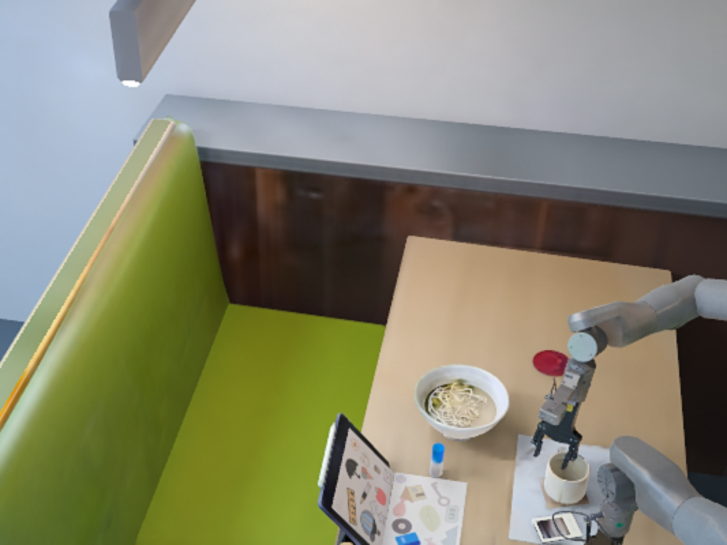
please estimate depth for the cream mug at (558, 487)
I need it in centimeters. 216
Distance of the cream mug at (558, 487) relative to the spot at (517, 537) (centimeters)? 13
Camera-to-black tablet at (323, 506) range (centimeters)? 200
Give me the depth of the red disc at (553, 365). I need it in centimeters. 254
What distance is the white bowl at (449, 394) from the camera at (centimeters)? 236
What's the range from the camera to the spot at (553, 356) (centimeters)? 257
